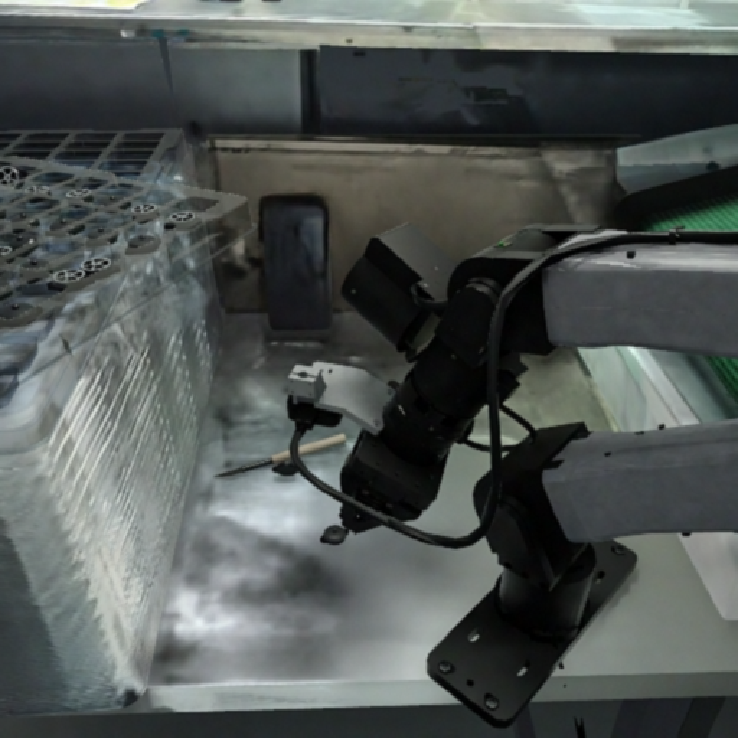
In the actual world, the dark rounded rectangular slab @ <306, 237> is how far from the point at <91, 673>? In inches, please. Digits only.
21.8

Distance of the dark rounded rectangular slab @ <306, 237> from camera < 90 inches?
yes

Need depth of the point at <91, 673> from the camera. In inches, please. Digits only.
18.4

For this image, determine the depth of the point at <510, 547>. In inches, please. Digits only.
18.7

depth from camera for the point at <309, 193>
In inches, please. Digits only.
33.9

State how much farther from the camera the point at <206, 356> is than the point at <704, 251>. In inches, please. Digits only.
17.5

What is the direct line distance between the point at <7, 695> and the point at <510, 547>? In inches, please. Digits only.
13.4

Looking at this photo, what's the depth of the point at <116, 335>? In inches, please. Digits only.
19.4

